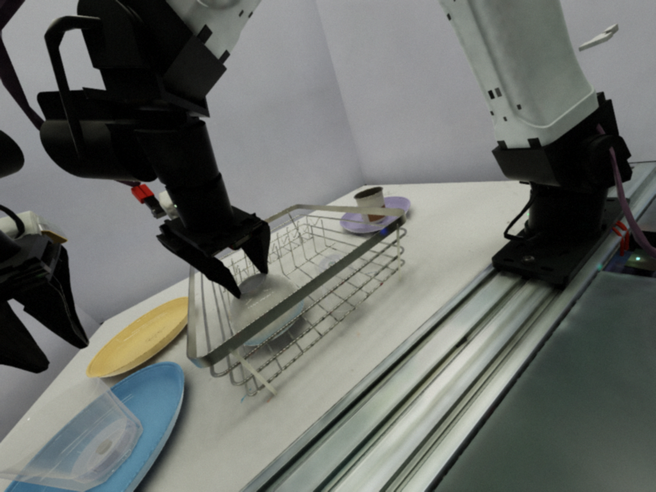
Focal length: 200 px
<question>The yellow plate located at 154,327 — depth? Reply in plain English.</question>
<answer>The yellow plate located at 154,327 has a depth from the camera of 18.8 in.</answer>
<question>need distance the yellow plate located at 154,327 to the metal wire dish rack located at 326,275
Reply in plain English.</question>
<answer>The distance of the yellow plate located at 154,327 from the metal wire dish rack located at 326,275 is about 19.8 in.</answer>
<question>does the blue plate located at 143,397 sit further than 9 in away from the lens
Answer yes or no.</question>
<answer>yes</answer>
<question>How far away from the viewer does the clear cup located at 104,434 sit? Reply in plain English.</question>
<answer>The estimated depth of the clear cup located at 104,434 from the camera is 8.5 in.</answer>
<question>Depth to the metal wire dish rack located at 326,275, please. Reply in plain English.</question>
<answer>The z-distance from the camera to the metal wire dish rack located at 326,275 is 8.8 in.</answer>
